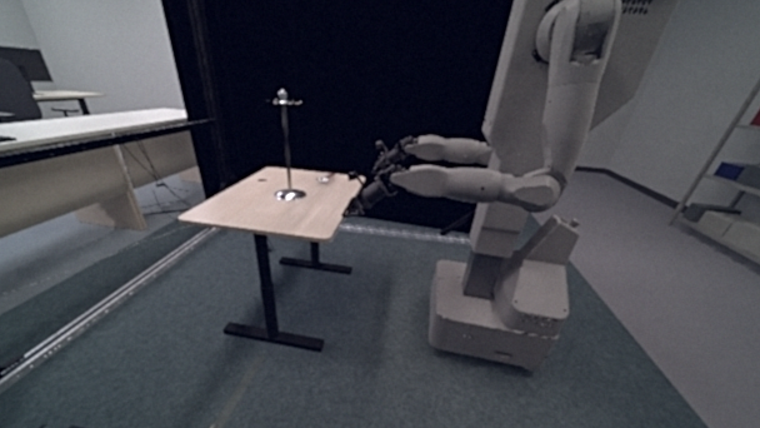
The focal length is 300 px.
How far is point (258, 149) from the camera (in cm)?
252.9
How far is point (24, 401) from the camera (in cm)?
112.0
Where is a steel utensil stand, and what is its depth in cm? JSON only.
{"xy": [299, 194], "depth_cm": 136.8}
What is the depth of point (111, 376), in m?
1.23
